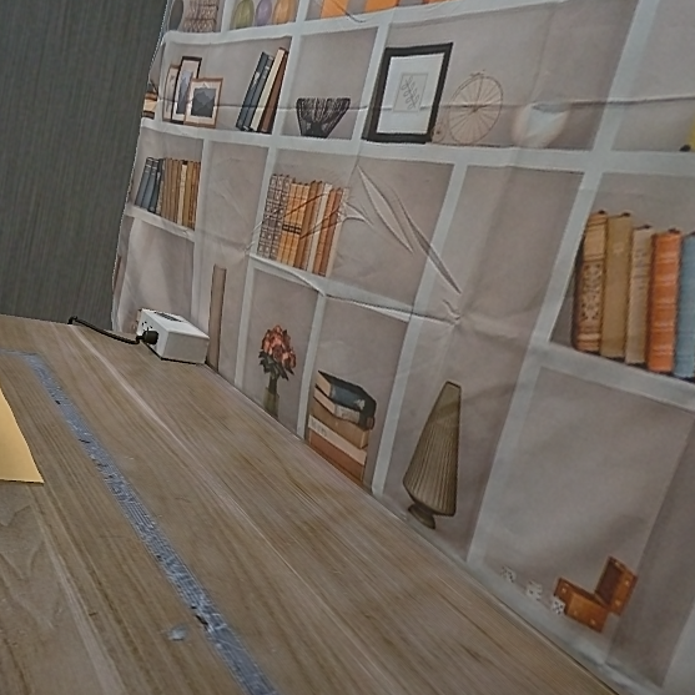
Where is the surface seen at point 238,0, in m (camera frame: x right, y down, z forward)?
(-0.160, -0.507, 1.136)

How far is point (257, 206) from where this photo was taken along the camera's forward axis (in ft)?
3.413

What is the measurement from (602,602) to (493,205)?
34.9 centimetres

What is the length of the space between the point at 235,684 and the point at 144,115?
1182 mm

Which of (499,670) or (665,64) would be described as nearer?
(499,670)

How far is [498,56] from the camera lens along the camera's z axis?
0.715 m

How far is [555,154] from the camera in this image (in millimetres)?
649

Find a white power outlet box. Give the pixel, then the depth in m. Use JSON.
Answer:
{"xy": [187, 341], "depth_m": 1.133}

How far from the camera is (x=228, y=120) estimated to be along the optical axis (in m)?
1.125

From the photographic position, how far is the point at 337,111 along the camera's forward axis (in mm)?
908

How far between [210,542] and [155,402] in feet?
1.170

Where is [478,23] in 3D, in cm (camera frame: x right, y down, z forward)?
(12.4, -30.7, 74.0)

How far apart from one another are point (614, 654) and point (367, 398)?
1.169 ft

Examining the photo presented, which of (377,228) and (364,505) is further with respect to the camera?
(377,228)

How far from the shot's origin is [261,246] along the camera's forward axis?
1.022m

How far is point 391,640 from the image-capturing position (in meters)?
0.510

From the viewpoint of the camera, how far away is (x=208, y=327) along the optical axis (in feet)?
3.792

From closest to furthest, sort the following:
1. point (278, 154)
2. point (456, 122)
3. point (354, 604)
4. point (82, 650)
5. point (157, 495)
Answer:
point (82, 650)
point (354, 604)
point (157, 495)
point (456, 122)
point (278, 154)
